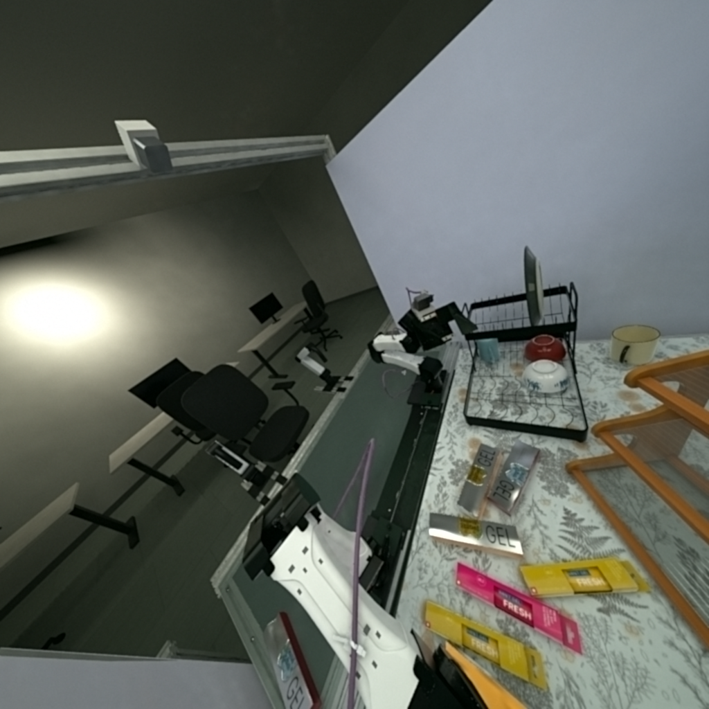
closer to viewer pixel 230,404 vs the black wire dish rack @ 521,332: black wire dish rack @ 521,332
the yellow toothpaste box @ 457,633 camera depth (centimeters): 38.2
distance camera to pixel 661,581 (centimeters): 33.7
